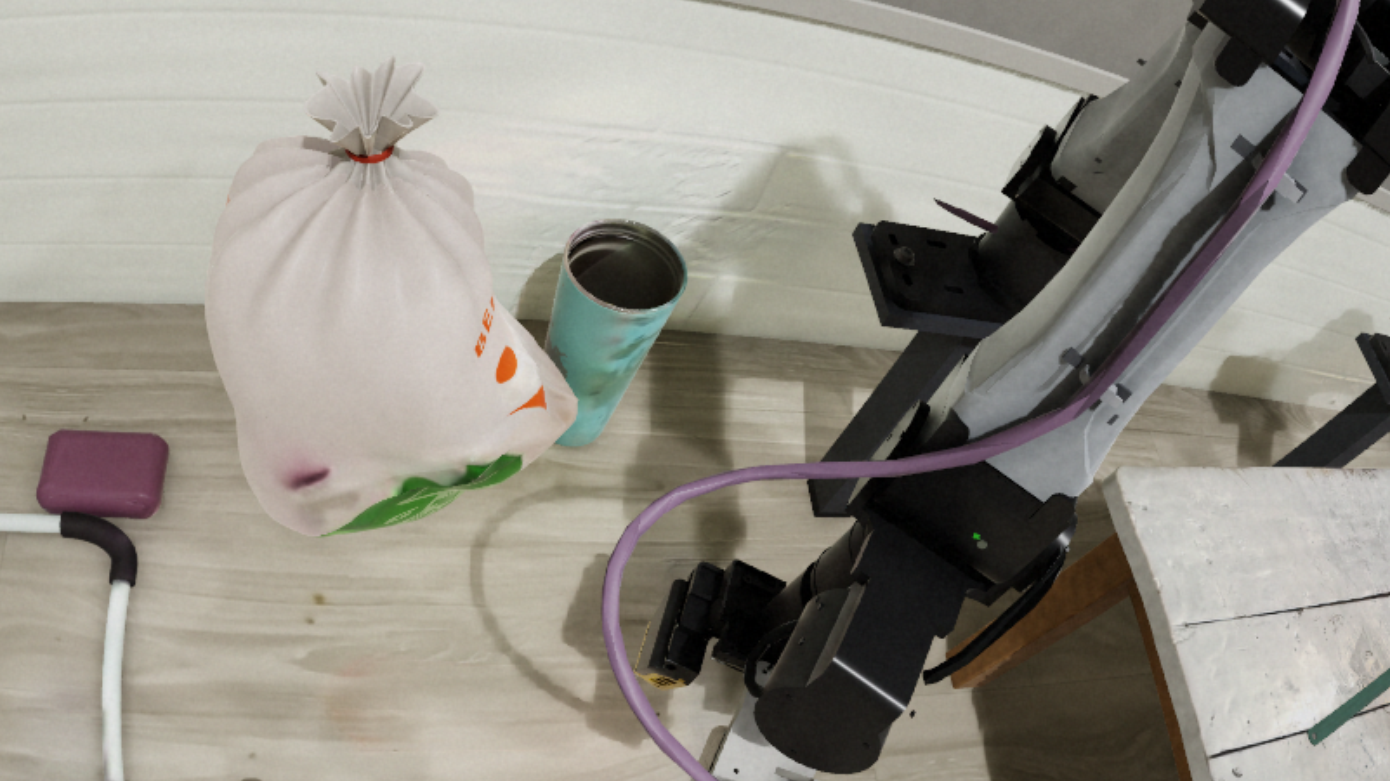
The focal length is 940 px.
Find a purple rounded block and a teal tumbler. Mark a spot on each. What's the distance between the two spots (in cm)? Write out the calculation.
Purple rounded block: pixel (80, 476), depth ≈ 67.9 cm
Teal tumbler: pixel (646, 301), depth ≈ 73.7 cm
Difference across the image ≈ 47.7 cm
Depth difference = 73.7 − 67.9 = 5.8 cm
Distance = √(difference across the image² + depth difference²) = √(47.7² + 5.8²) = 48.1 cm
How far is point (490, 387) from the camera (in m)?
0.587
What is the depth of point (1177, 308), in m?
0.246
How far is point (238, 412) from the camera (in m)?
0.601
